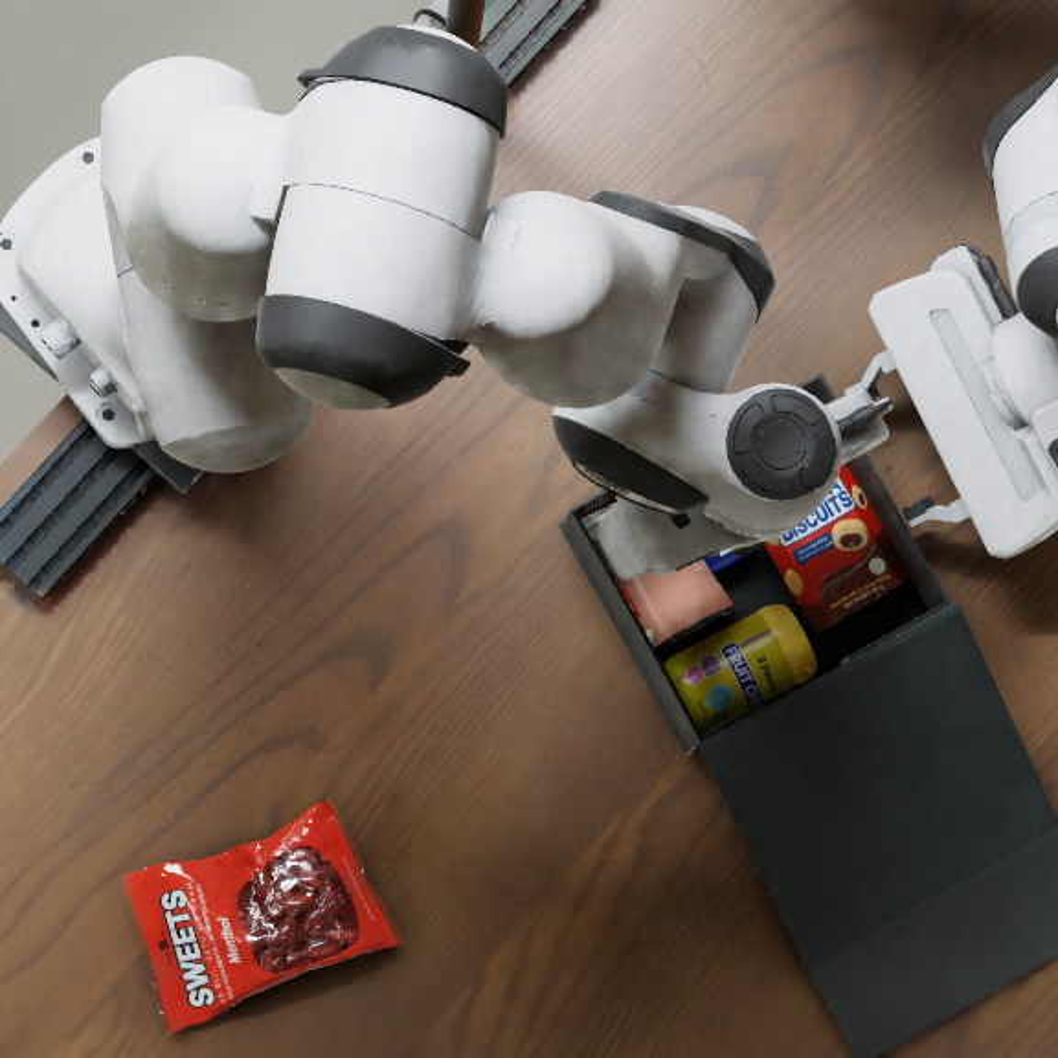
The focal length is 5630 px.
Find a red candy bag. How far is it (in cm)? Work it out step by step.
Pixel: (201, 913)
Edges: (145, 955), (364, 874)
Size in pixels = sqrt((364 - 145)^2 + (955 - 874)^2) = 233 px
True size ≈ 15.5 cm
Distance from the camera = focal length * true size / size in pixels = 5630 * 15.5 / 233 = 374.5 cm
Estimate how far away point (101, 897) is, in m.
3.77
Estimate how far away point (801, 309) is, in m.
3.88
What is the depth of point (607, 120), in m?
3.88
